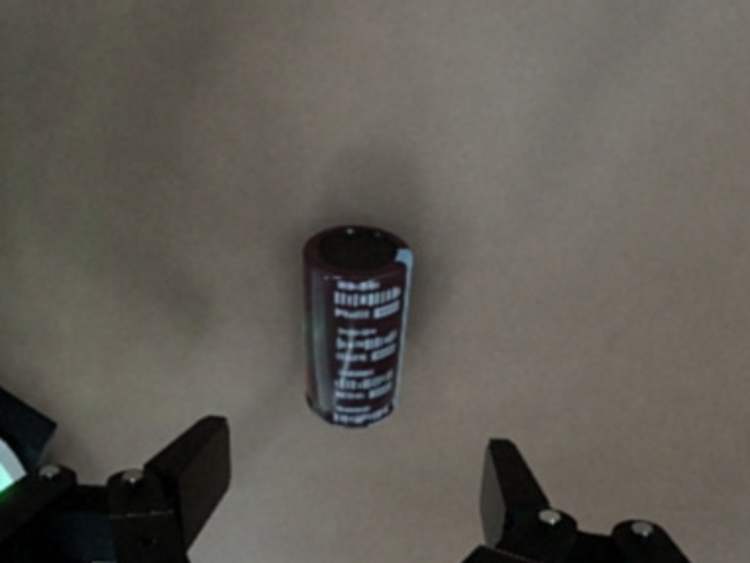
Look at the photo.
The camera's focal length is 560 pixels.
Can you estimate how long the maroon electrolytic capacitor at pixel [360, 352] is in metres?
0.067 metres
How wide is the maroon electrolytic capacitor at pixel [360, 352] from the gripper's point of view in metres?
0.031 metres
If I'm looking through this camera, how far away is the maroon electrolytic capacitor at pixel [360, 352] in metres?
0.161 metres
